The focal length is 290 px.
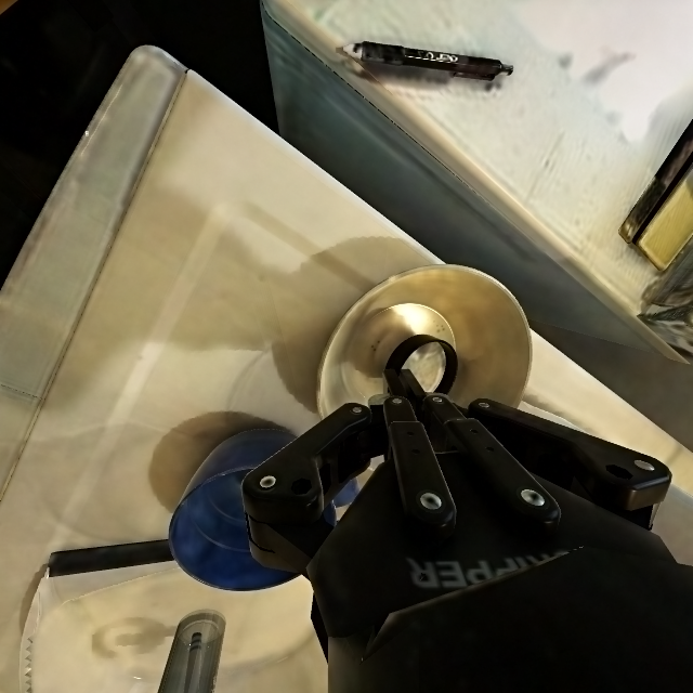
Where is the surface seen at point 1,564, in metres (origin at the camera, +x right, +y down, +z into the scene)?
(-0.258, 0.163, 0.214)

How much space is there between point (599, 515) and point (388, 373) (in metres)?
0.101

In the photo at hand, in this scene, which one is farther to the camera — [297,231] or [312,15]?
[312,15]

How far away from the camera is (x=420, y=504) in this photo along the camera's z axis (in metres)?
0.068

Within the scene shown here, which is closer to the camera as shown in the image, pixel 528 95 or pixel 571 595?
pixel 571 595

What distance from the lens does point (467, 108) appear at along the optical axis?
0.250 meters

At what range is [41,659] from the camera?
216 millimetres

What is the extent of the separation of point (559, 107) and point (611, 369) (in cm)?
73.0

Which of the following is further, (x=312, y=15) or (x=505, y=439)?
(x=312, y=15)

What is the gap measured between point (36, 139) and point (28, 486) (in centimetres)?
128.2

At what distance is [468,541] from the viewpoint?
6.6cm

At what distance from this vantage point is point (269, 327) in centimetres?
19.9

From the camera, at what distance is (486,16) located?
0.760ft

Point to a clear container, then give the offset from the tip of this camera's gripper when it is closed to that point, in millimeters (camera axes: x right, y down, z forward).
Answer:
(183, 668), offset (-158, 231, 54)

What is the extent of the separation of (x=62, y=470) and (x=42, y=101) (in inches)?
51.59

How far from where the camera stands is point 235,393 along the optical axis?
0.210 metres

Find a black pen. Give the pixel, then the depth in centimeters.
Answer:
[465, 66], 23.1 centimeters

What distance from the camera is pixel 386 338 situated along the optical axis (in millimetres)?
209

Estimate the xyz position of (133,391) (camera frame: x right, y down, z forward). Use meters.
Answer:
(-0.145, 0.031, 0.195)
